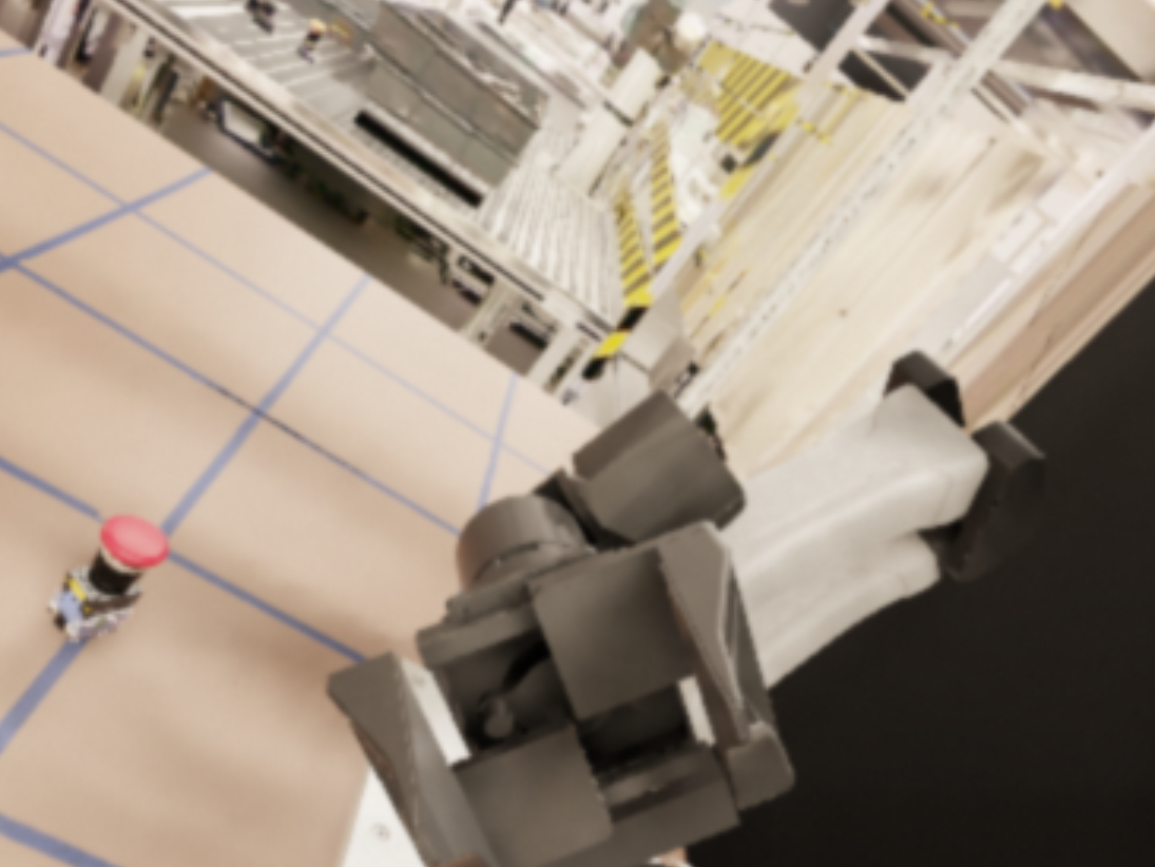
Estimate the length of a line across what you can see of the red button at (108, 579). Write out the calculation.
True size ≈ 8.7 cm
Endpoints: (66, 637), (151, 522)
Size in the image = √((151 − 66)² + (637 − 522)²) = 143 px
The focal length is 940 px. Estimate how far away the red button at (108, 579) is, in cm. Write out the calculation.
Distance = focal length × true size / size in the image = 940 × 8.7 / 143 = 57.2 cm
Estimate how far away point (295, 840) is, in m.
0.56
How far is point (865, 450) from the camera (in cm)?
48.1
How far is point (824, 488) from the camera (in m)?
0.47
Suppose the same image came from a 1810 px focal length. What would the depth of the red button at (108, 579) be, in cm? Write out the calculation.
Distance = focal length × true size / size in the image = 1810 × 8.7 / 143 = 110.1 cm
